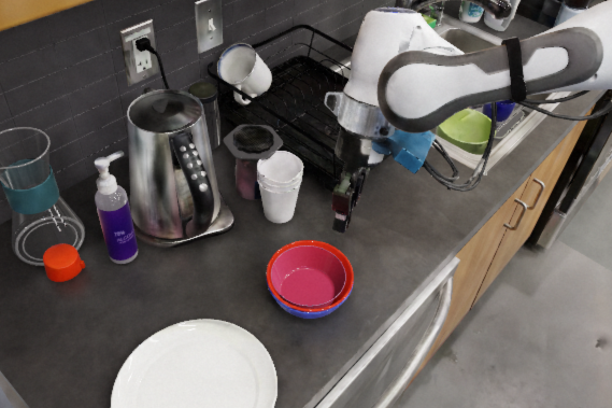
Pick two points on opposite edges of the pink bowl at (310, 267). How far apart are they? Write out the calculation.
Real span ≈ 12.0 cm
Edge pixels: (271, 277), (346, 277)
Span in the image = 346 − 271 = 75 px
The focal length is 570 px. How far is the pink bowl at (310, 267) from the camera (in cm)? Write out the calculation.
Distance from the camera = focal length × real span ÷ span in the image = 570 × 12.0 ÷ 75 = 91.2 cm
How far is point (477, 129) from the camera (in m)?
1.476
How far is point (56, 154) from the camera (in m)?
1.014
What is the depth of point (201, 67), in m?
1.189
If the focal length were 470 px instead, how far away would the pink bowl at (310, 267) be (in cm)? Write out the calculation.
Distance from the camera = focal length × real span ÷ span in the image = 470 × 12.0 ÷ 75 = 75.2 cm
